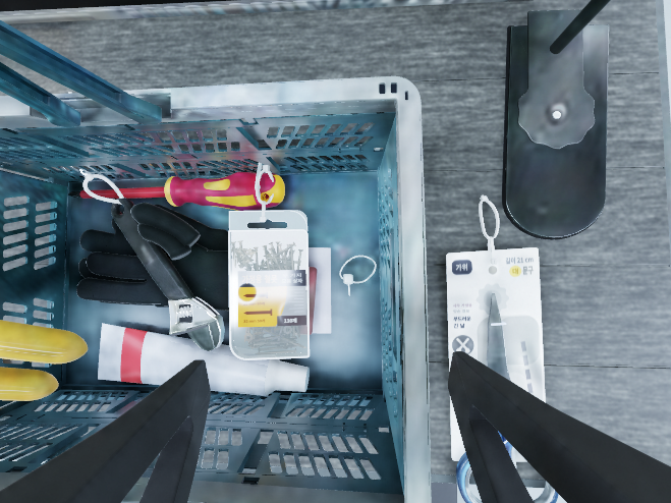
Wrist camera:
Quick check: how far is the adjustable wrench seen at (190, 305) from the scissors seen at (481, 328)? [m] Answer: approx. 0.235m
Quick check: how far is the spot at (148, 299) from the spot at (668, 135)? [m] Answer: approx. 0.451m
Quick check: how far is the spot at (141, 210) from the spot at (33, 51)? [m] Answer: approx. 0.161m
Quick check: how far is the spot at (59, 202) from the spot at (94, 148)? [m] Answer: approx. 0.122m
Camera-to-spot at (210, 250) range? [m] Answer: approx. 0.290m
